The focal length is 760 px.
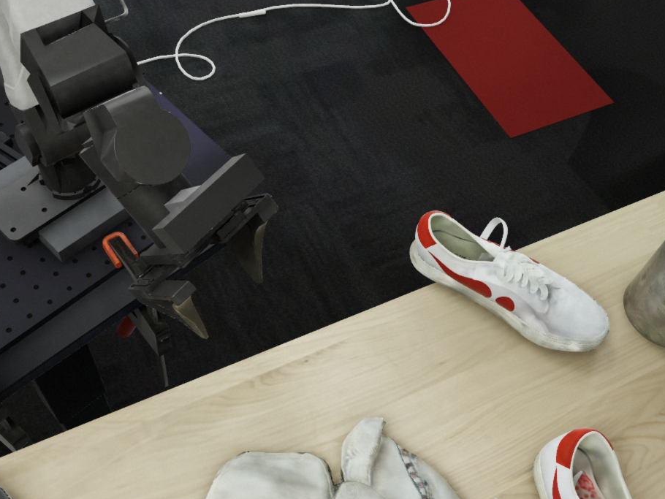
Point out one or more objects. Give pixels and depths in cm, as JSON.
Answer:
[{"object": "white shoe", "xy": [503, 277], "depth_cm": 81.0}]

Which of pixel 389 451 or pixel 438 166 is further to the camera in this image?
pixel 438 166

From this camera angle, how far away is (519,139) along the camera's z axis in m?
2.23

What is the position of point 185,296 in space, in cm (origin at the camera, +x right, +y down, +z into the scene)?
(-11.9, 3.8, 61.3)

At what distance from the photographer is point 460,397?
0.80 metres

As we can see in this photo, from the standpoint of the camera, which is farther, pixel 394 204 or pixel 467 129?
pixel 467 129

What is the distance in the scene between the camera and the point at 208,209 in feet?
1.89

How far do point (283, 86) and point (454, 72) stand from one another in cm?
53.5

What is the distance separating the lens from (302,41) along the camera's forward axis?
2.37m

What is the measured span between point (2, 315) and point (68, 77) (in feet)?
1.12

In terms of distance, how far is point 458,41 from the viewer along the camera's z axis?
2.44 meters

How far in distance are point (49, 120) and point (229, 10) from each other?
1915mm

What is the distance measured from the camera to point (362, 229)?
2.00 m

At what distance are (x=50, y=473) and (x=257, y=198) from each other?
1.085 feet

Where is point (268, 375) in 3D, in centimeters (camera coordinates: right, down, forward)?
(-6.7, 13.2, 79.8)

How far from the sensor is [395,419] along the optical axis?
2.572 feet

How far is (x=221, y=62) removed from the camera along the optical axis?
7.504ft

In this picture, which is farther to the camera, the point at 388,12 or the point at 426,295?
the point at 388,12
